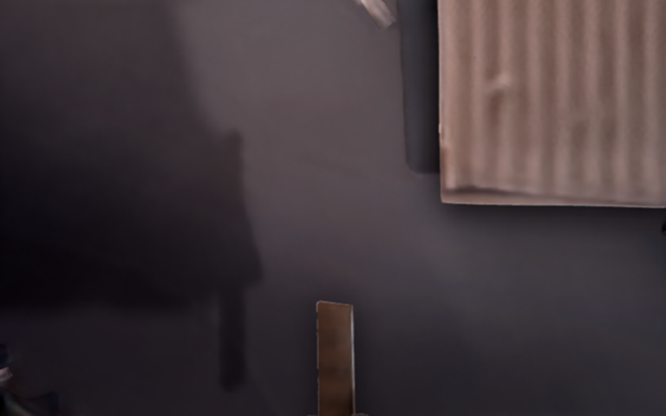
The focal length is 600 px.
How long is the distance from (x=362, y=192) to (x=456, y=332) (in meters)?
0.039

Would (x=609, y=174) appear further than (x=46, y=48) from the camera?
No

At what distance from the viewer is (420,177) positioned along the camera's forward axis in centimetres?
14.4

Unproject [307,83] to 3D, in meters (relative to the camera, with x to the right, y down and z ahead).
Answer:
(-0.006, -0.031, 0.148)

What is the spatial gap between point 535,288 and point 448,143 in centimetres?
4.0

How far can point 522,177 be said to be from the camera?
13.2 cm

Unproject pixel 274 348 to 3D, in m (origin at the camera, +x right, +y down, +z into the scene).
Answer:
(-0.014, 0.033, 0.140)

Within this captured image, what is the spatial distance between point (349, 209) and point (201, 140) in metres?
0.040

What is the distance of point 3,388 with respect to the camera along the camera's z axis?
5.55 inches

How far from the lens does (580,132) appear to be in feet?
0.434

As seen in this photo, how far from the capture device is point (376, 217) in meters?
0.143

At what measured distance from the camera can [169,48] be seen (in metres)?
0.150

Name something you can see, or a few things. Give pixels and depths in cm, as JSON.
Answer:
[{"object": "short brown strip", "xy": [334, 329], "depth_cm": 10.6}]

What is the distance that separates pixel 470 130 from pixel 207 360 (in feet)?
0.264

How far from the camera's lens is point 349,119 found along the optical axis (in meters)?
0.147

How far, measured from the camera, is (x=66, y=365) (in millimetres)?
141
